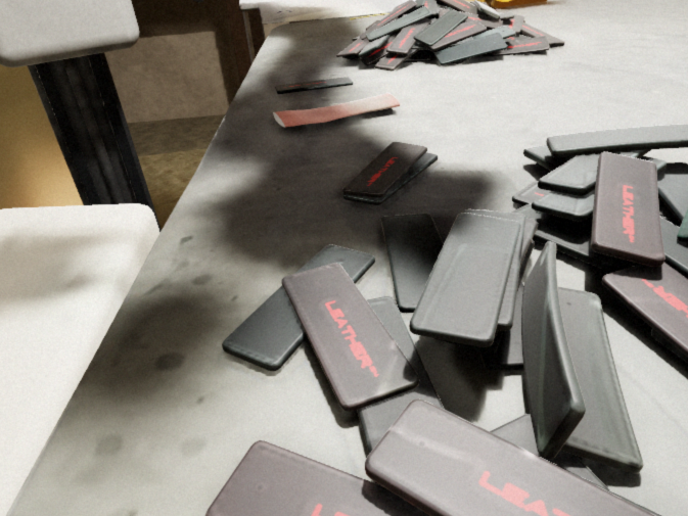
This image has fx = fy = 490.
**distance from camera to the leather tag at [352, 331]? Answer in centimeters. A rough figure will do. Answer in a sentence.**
It's roughly 15cm from the lens.

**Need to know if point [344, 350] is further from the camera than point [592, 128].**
no

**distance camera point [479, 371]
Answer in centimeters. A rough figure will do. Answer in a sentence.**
The camera is 14cm from point [479, 371].

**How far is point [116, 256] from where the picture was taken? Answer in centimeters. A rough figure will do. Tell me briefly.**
42cm, roughly.

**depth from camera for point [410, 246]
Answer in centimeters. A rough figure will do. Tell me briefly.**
Close to 19cm.

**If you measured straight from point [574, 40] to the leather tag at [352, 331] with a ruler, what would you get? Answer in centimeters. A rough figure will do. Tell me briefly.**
About 49cm apart.

